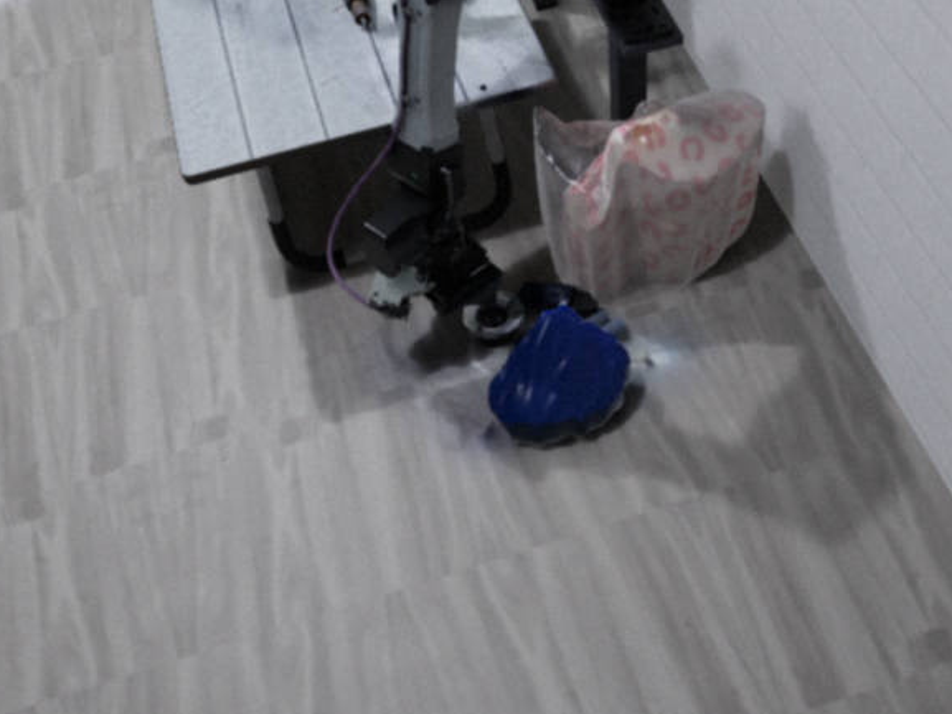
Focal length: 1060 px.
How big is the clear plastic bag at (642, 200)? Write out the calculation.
Real size ≈ 30.1 cm
Edge pixels: (541, 210), (755, 190)
Apparent size = √((755 - 541)² + (210 - 190)²) = 215 px
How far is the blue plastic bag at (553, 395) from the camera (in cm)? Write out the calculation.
Real size ≈ 17.9 cm
Edge pixels: (522, 441), (601, 328)
Apparent size = √((601 - 522)² + (441 - 328)²) = 138 px
Depth = focal length × real size / apparent size = 1060 × 17.9 / 138 = 137.5 cm
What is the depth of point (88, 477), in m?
1.405
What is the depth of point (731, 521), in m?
1.314
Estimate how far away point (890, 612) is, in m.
1.239
